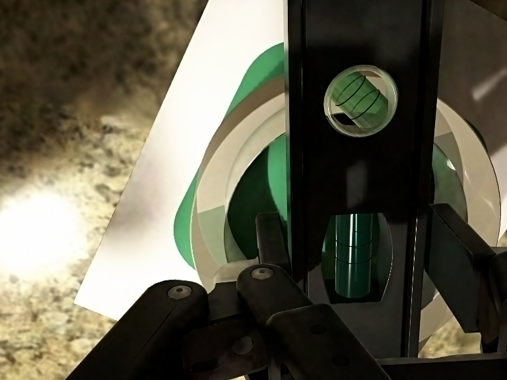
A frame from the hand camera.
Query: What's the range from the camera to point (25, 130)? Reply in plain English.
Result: Approximately 26.0 centimetres.
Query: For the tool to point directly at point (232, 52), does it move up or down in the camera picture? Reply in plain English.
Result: Nudge it up.
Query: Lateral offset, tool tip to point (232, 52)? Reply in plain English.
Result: Probably 3.6 centimetres to the left.
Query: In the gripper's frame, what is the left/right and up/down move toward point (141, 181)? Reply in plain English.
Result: Shift 6.9 centimetres to the left and 0.7 centimetres up.
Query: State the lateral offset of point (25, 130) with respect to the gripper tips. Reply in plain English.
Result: Estimate: 13.4 centimetres to the left.
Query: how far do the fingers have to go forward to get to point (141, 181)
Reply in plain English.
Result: I'd say 3.3 centimetres.
